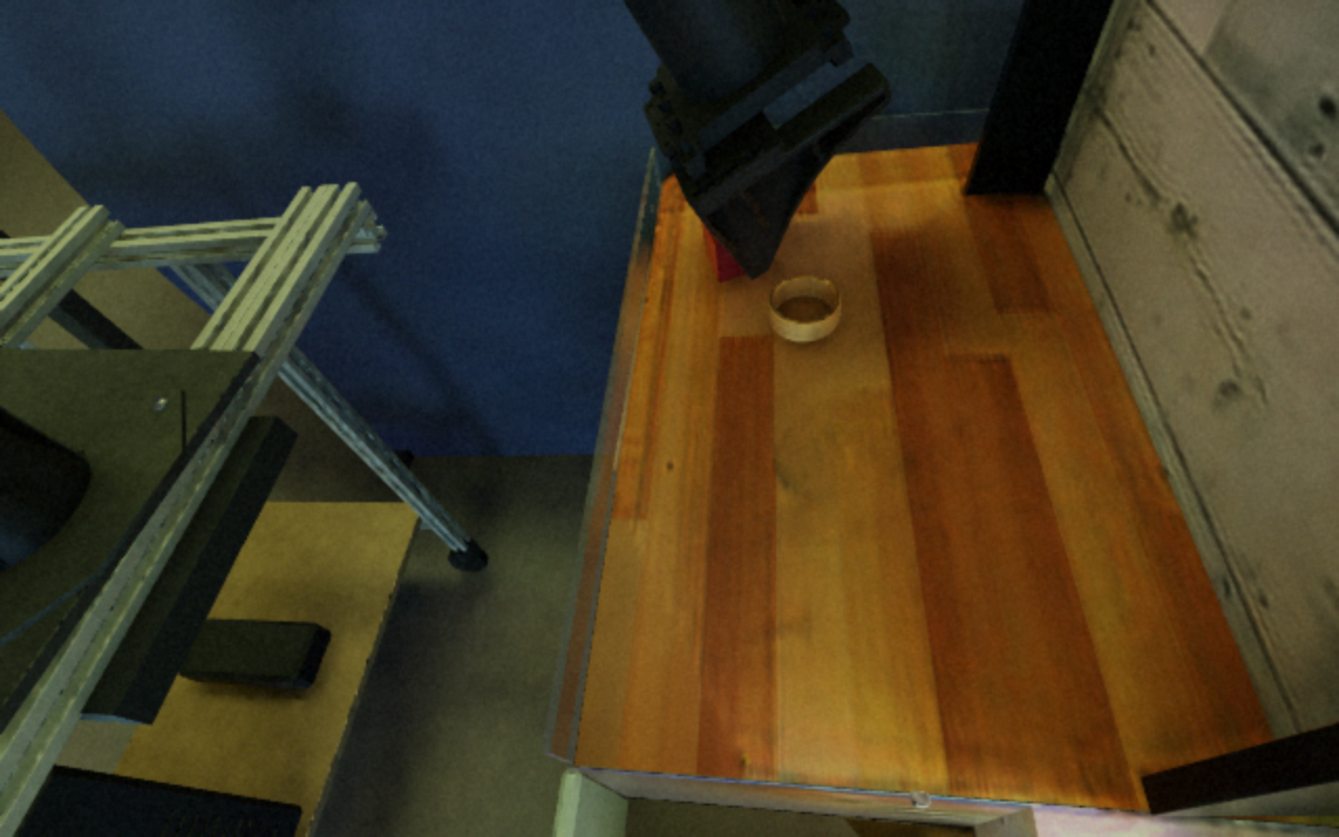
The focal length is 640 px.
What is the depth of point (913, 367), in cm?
33.5
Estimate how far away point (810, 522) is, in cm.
29.2
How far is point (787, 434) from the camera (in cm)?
32.2
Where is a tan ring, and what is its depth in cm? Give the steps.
Location: (800, 287)
Endpoints: (768, 308), (840, 308)
Size in the image = 840 - 768 = 72 px
Physical size ≈ 3.9 cm
Distance from the camera = focal length × physical size / size in the image = 640 × 3.9 / 72 = 34.7 cm
